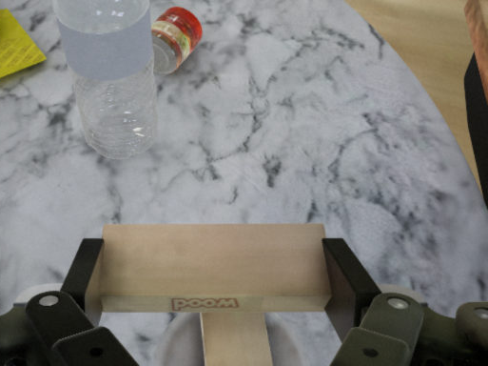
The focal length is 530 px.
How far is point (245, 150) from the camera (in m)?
0.443
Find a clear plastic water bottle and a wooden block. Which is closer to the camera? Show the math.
Clear plastic water bottle: pixel (117, 118), depth ≈ 39.6 cm
Wooden block: pixel (240, 261), depth ≈ 16.8 cm
Depths: 16.8 < 39.6
Answer: wooden block
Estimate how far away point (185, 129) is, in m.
0.459
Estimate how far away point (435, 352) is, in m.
0.124
